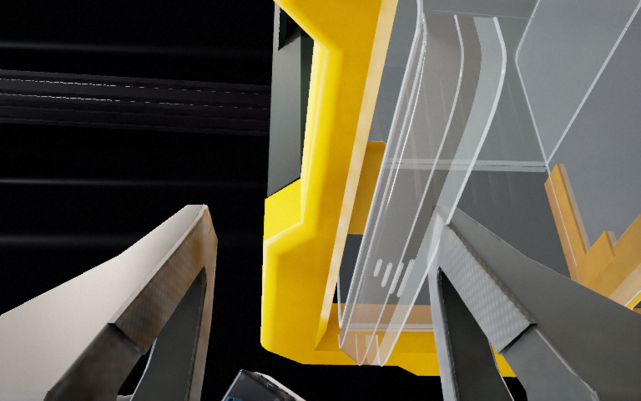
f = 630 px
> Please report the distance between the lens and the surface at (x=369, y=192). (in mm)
154
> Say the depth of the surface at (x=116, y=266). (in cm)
9.7
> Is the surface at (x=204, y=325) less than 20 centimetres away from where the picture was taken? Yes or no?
yes
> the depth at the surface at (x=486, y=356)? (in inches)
4.7
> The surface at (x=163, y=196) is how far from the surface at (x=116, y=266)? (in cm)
149.0
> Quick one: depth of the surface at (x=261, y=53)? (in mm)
1469
